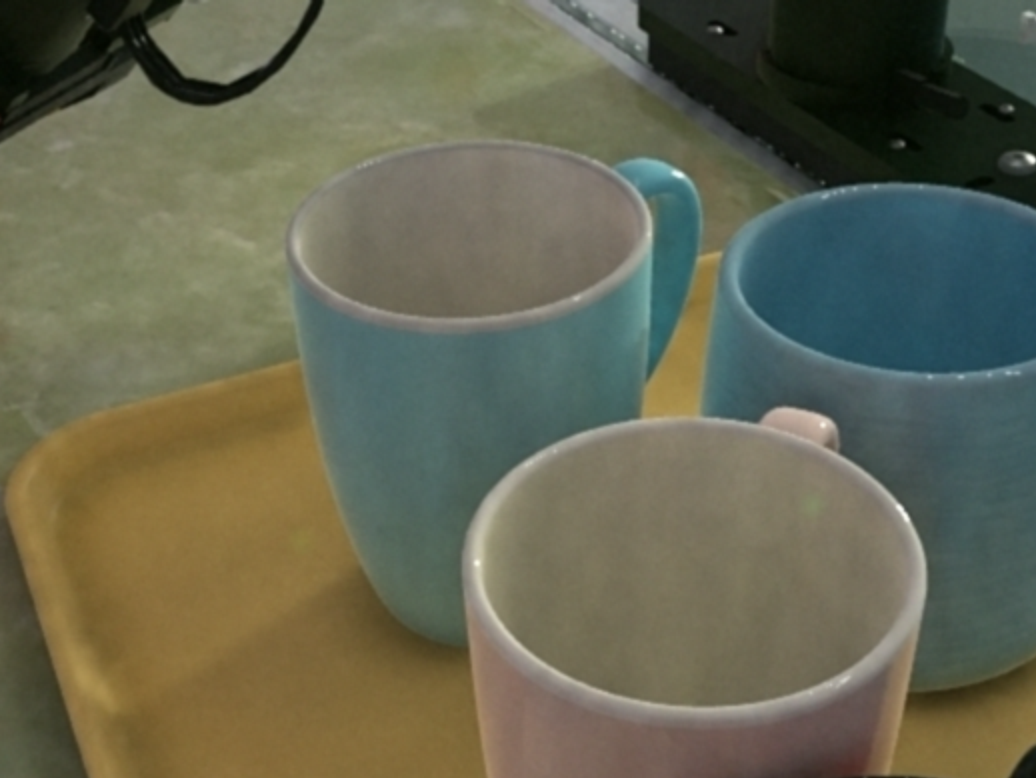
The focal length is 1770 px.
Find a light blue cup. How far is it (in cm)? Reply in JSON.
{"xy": [413, 321], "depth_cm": 36.6}
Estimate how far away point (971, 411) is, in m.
0.373
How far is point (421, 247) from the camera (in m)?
0.441
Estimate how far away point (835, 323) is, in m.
0.460
